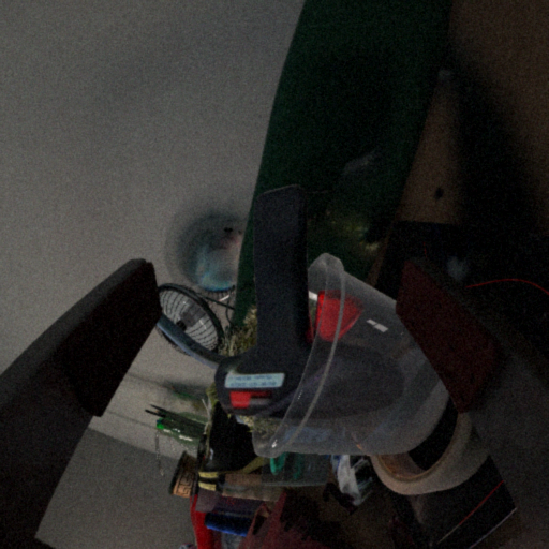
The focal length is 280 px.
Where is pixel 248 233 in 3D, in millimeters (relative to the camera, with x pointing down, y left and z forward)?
(-46, 29, 302)

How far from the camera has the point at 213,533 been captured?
47.2 cm

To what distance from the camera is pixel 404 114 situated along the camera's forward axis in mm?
222

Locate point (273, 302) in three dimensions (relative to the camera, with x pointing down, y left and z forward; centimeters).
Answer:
(1.3, 0.0, 12.6)

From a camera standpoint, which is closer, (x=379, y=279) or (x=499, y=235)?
(x=499, y=235)

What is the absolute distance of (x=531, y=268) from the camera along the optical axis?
9.5cm

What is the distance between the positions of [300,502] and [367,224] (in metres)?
0.323

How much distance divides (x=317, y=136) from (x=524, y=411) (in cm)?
26.1

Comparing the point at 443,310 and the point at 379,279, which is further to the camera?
the point at 379,279

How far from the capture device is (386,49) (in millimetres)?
192

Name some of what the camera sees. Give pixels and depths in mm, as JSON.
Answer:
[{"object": "yellow measuring tape", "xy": [252, 465], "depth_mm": 348}]

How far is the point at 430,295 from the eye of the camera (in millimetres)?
55

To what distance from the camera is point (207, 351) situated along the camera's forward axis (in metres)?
0.173

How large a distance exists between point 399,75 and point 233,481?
21.17 inches

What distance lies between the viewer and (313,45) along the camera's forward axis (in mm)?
198

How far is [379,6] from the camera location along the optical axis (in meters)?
0.169

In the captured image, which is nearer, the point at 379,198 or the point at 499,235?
the point at 499,235

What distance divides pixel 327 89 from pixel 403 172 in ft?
0.373
